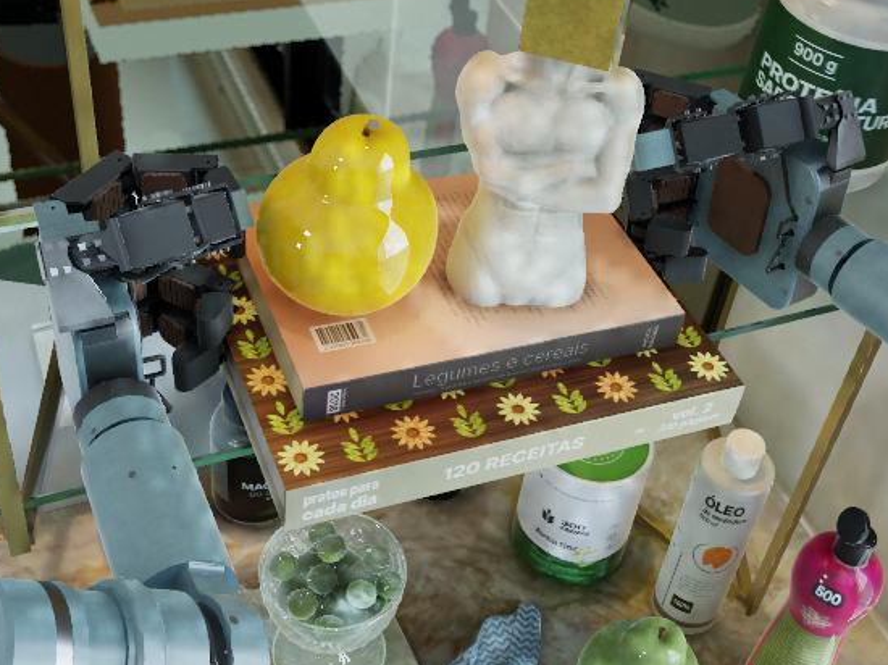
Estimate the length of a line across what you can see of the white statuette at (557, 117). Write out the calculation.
True size ≈ 9.3 cm
Endpoints: (460, 112), (640, 122)
Size in the image = √((640 - 460)² + (122 - 112)²) = 180 px
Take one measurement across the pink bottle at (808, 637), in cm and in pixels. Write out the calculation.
True size ≈ 5.5 cm
Endpoints: (772, 619), (839, 653)
Size in the image = √((839 - 772)² + (653 - 619)²) = 75 px
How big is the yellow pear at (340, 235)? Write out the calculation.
True size ≈ 9.4 cm
Endpoints: (282, 291), (411, 167)
Size in the image = √((411 - 282)² + (291 - 167)²) = 179 px
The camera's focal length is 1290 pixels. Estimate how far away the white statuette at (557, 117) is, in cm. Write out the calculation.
Distance = focal length · true size / size in the image = 1290 · 9.3 / 180 = 66.7 cm
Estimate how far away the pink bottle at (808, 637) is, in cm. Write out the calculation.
Distance = focal length · true size / size in the image = 1290 · 5.5 / 75 = 94.6 cm
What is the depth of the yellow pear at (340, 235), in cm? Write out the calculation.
Distance = focal length · true size / size in the image = 1290 · 9.4 / 179 = 67.7 cm
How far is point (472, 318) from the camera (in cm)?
71.1
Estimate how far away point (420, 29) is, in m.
0.889
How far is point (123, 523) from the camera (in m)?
0.544
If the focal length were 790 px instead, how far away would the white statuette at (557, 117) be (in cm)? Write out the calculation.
Distance = focal length · true size / size in the image = 790 · 9.3 / 180 = 40.8 cm
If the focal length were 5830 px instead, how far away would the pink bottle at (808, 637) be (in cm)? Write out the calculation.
Distance = focal length · true size / size in the image = 5830 · 5.5 / 75 = 427.5 cm
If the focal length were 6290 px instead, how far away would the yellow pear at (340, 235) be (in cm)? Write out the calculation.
Distance = focal length · true size / size in the image = 6290 · 9.4 / 179 = 330.3 cm
